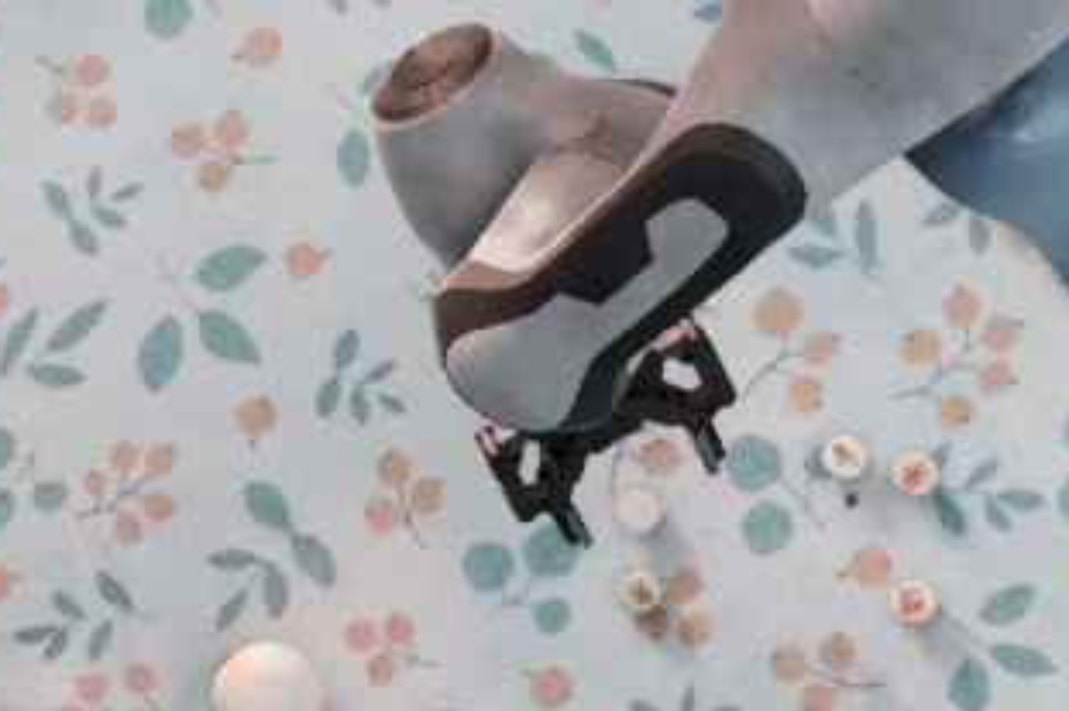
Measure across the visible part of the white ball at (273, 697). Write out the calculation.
Physical span ≈ 6.3 cm
Opposite edges: (213, 697), (322, 697)
Span in pixels = 322 - 213 = 109 px
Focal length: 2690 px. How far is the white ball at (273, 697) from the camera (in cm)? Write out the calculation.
Distance from the camera = focal length · physical span / span in pixels = 2690 · 6.3 / 109 = 155.5 cm
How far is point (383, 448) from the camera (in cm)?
160.5
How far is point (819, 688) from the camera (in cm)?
155.6
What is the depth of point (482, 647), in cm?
158.8
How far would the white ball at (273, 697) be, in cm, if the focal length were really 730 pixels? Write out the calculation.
Distance from the camera = focal length · physical span / span in pixels = 730 · 6.3 / 109 = 42.2 cm
